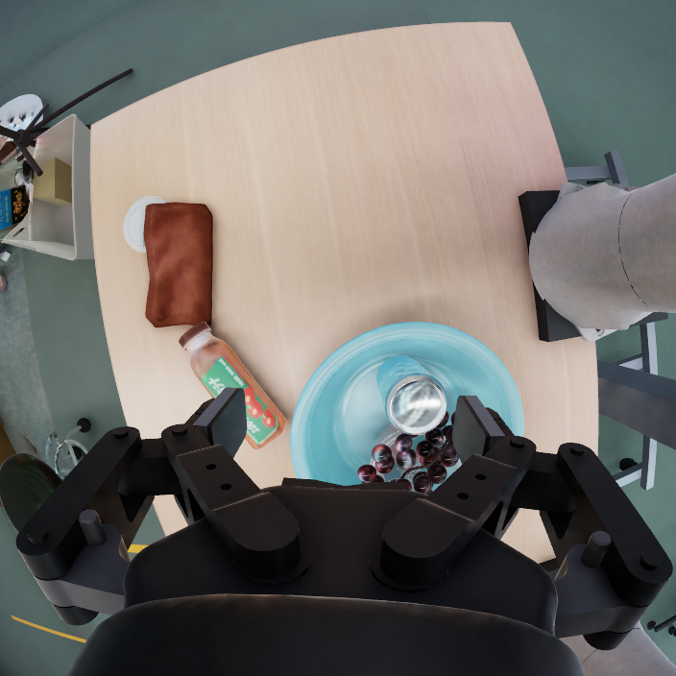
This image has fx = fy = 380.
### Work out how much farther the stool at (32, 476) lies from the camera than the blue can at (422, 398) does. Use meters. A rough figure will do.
0.44

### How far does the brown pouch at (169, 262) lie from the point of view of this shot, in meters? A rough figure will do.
0.40

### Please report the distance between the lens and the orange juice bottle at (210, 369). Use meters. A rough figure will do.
0.38

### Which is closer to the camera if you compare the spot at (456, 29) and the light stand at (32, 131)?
spot at (456, 29)

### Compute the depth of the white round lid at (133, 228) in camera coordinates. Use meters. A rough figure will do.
0.41

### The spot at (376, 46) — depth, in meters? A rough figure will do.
0.38

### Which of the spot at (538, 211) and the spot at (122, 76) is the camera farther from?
spot at (122, 76)

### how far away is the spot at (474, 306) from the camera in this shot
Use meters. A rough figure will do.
0.40

